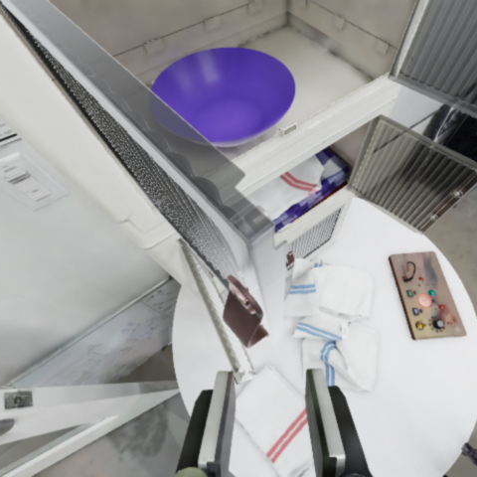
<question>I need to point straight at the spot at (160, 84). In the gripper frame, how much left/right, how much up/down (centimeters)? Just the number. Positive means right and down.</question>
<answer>[-15.9, -18.8]</answer>
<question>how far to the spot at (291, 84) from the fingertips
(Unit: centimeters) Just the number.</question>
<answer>37.9</answer>
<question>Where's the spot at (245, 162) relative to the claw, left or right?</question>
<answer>left</answer>
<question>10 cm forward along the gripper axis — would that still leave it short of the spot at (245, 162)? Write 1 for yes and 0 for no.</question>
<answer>1</answer>
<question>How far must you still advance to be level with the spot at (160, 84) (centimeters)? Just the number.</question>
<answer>33.9</answer>
